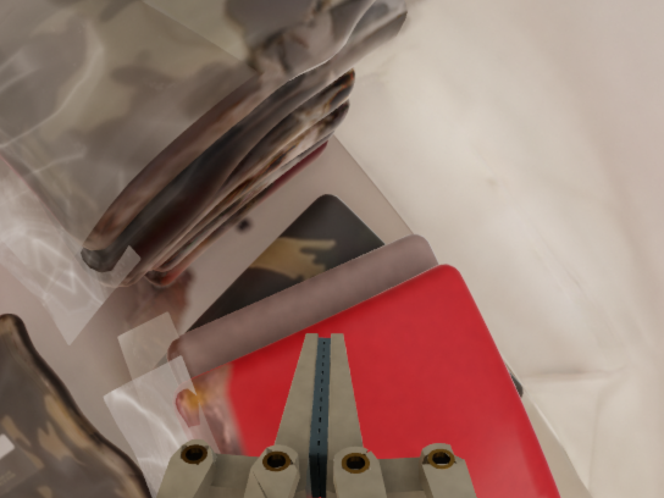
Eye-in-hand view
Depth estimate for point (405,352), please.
About 0.215 m from the camera.

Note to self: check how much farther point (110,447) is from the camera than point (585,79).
Point (110,447) is 0.056 m farther back.

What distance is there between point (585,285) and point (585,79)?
About 0.143 m.

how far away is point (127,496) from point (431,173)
roughly 0.311 m

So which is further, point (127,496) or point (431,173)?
It's point (431,173).

